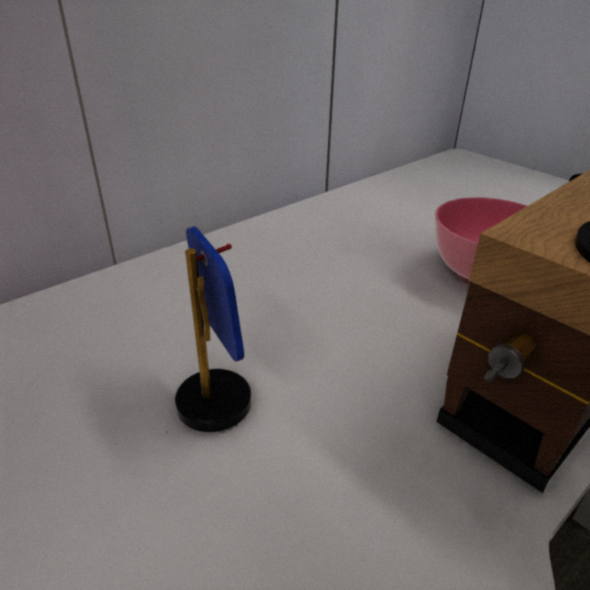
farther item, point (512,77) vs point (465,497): point (512,77)
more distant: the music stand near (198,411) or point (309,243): point (309,243)
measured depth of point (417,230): 78.9 cm
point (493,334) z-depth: 37.8 cm
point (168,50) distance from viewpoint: 62.0 cm
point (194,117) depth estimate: 68.3 cm
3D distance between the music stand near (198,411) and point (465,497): 23.3 cm
